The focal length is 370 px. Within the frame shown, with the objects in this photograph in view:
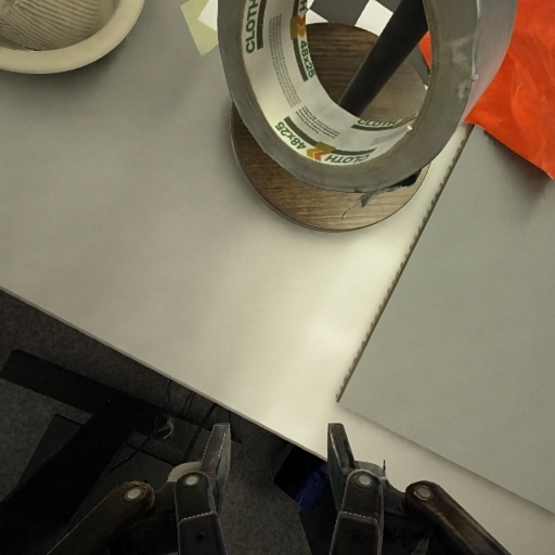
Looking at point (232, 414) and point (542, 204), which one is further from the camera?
point (232, 414)

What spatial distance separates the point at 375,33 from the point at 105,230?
281mm

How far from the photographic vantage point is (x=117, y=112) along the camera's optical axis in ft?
0.940

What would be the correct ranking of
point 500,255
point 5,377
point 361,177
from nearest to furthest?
point 361,177 → point 500,255 → point 5,377

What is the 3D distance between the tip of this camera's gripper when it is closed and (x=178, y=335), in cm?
14.0

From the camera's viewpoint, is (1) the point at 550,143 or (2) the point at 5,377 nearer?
(1) the point at 550,143

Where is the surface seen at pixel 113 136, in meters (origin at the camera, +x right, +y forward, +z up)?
(-0.128, 0.286, 0.110)

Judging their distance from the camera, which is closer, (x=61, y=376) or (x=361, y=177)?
(x=361, y=177)

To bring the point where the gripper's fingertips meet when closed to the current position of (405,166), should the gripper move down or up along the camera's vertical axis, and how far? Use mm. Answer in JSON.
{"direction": "up", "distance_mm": 120}

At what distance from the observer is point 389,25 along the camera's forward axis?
18.2cm

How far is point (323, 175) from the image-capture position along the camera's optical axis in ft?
0.539

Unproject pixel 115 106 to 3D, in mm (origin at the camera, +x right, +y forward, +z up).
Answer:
(-127, 287, 134)

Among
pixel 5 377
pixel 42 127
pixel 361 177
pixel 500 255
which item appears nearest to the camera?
pixel 361 177

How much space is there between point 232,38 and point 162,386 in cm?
98.0

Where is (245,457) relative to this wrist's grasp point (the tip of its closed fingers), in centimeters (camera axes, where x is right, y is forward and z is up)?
(-8.9, 84.3, -42.5)

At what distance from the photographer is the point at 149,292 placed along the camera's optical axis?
0.936 ft

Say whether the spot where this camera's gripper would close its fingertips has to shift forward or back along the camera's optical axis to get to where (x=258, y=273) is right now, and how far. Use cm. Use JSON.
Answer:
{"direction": "forward", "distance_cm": 12.2}

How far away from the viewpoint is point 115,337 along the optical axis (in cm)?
28.1

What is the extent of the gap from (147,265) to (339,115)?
0.181 metres

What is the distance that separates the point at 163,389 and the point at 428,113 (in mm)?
1011

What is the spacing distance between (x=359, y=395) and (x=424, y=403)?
0.188ft

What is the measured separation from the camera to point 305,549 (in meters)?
1.033

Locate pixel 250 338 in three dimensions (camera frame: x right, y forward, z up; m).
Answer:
(-0.021, 0.295, -0.049)

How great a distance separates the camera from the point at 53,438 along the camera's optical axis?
86.8 cm

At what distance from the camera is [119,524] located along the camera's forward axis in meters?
0.111

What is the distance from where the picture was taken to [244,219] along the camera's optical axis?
0.298 meters

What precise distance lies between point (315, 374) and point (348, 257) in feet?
0.332
